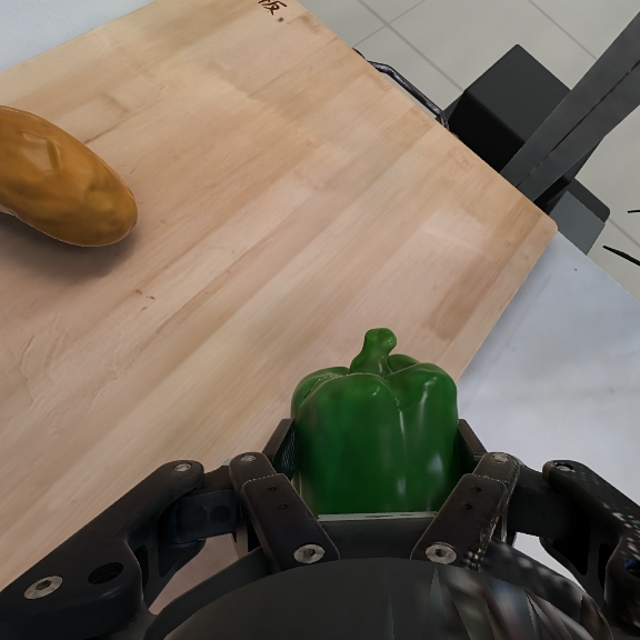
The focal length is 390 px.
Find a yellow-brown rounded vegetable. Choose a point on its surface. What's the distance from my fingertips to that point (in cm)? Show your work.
Where the fingertips would meet: pixel (373, 436), depth ≈ 18.0 cm
Yellow-brown rounded vegetable: pixel (73, 201), depth ≈ 19.0 cm
Ahead = object depth - fingertip depth = 19.0 - 18.0 = 1.0 cm
Right of the fingertips ≈ -14.5 cm
Down from the fingertips ≈ -11.0 cm
Total distance = √(ahead² + right² + down²) = √(1.0² + (-14.5)² + (-11.0)²) = 18.2 cm
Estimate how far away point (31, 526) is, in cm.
18.5
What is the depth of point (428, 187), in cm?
31.1
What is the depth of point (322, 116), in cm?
30.4
